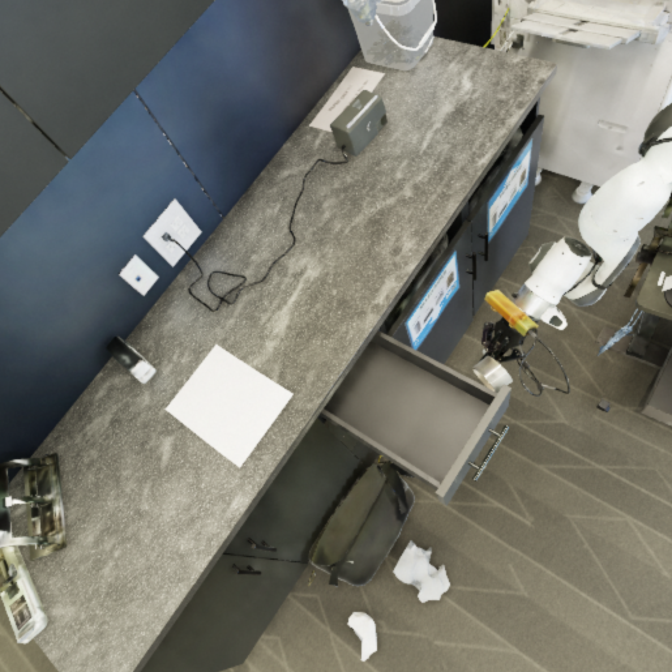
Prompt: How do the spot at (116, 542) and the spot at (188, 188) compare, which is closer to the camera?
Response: spot at (116, 542)

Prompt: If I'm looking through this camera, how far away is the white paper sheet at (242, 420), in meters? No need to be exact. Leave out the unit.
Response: 1.3

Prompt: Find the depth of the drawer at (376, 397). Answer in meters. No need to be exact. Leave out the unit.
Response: 1.4

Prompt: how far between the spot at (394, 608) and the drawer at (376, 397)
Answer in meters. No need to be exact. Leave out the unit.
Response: 0.9

